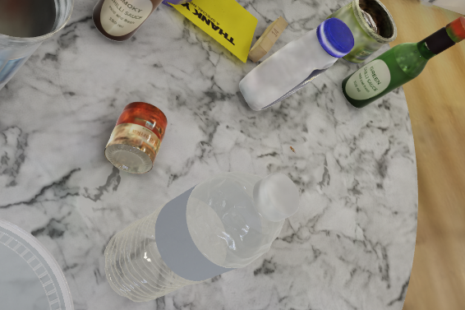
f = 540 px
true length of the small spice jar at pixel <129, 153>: 65 millimetres.
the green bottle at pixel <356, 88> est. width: 47 millimetres.
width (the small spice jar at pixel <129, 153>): 44 millimetres.
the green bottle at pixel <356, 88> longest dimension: 153 millimetres.
